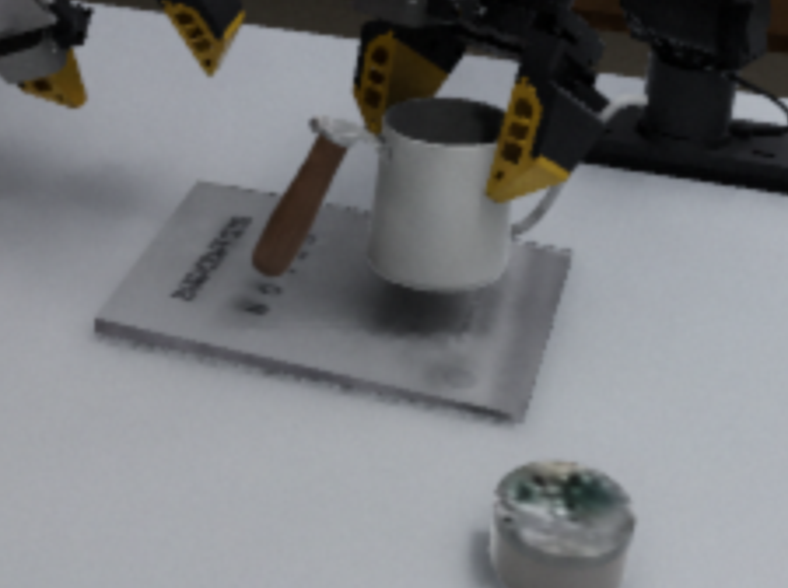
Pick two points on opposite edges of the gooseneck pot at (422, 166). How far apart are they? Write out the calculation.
Physical span ≈ 10.6 cm
Edge pixels: (403, 286), (420, 98)
Apparent span = sqrt((420 - 403)^2 + (286 - 98)^2) = 189 px
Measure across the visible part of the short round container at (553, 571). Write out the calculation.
Physical span ≈ 5.6 cm
Edge pixels: (490, 562), (623, 583)
Apparent span = sqrt((623 - 490)^2 + (583 - 562)^2) = 135 px
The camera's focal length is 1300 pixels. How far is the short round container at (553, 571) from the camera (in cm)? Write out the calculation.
Depth = focal length * physical span / apparent span = 1300 * 5.6 / 135 = 53.9 cm
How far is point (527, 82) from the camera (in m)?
0.64
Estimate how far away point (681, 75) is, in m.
0.88
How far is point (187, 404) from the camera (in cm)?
66.9
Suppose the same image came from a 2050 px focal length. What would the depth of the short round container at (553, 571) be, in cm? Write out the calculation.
Depth = focal length * physical span / apparent span = 2050 * 5.6 / 135 = 85.0 cm
